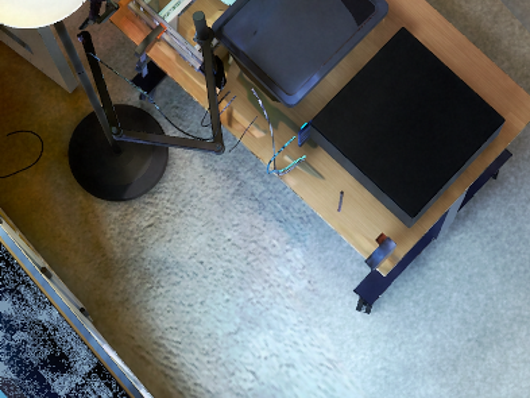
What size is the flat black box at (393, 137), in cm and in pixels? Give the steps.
Actual size ≈ 36.4 cm
Edges: (355, 179), (454, 71)
Size in pixels = sqrt((454 - 355)^2 + (179 - 71)^2) = 147 px
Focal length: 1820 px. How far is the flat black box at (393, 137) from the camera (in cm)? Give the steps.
Distance from the camera = focal length * actual size / size in pixels = 1820 * 36.4 / 147 = 450.7 cm
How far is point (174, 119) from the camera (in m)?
5.38
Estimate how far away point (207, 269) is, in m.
5.29
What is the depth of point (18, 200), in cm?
529.6
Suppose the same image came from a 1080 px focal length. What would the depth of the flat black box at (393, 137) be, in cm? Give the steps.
Distance from the camera = focal length * actual size / size in pixels = 1080 * 36.4 / 147 = 267.4 cm
